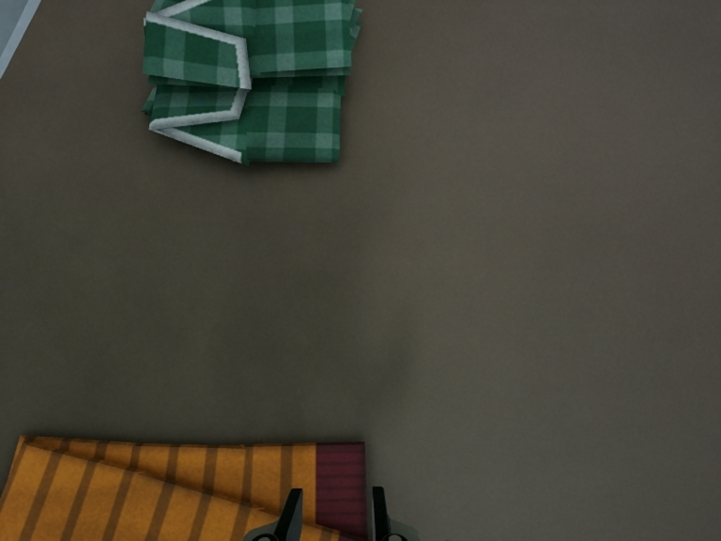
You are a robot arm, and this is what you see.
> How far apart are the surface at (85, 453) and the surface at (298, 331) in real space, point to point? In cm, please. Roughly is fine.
That's roughly 16 centimeters.
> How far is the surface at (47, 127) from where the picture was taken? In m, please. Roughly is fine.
Approximately 0.28 meters.
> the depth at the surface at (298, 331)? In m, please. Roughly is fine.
About 0.23 meters from the camera.
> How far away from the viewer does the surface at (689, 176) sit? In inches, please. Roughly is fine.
10 inches or so.
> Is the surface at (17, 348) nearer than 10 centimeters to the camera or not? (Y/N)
N
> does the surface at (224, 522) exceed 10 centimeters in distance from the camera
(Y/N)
Y
